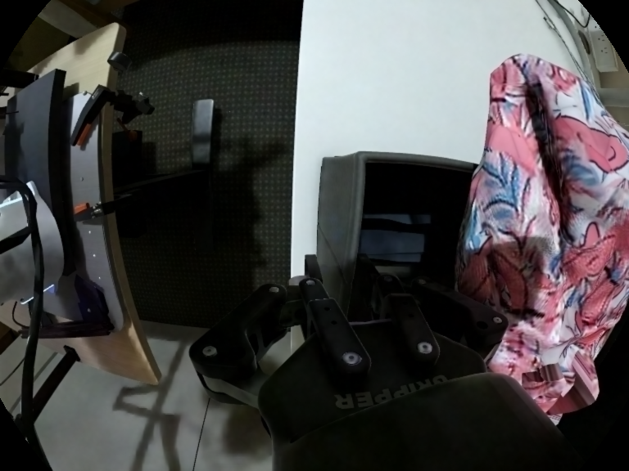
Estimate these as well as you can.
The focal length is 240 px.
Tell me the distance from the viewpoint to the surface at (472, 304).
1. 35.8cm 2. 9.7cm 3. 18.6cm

2.

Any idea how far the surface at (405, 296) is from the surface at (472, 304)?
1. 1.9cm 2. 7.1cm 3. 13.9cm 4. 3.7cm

4.

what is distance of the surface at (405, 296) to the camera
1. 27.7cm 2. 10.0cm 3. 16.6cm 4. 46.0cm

2.

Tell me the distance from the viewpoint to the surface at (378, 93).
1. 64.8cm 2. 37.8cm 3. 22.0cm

3.

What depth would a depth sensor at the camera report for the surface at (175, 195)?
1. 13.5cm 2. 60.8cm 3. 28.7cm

2.

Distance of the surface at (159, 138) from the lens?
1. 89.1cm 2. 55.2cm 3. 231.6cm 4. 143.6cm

1.

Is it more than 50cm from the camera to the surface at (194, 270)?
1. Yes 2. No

1.

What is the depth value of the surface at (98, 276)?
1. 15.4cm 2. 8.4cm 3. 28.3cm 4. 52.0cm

3.

